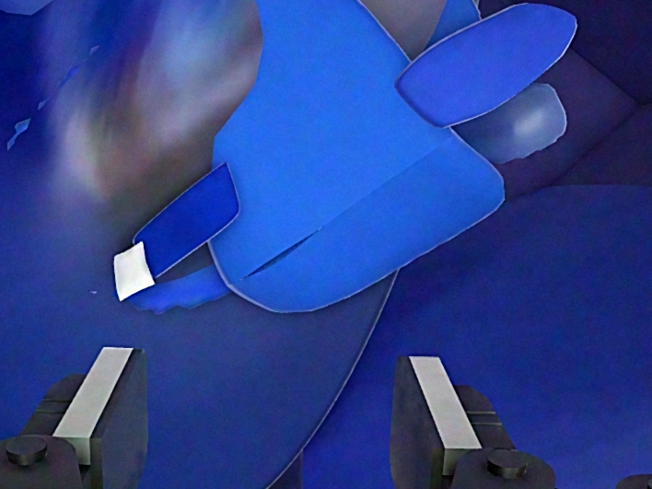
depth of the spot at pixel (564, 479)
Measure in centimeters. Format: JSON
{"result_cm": 43.8}
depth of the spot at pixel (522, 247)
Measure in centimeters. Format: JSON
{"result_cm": 82.6}
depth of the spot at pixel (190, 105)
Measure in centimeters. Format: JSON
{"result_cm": 54.2}
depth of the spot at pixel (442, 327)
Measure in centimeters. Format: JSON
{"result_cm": 70.9}
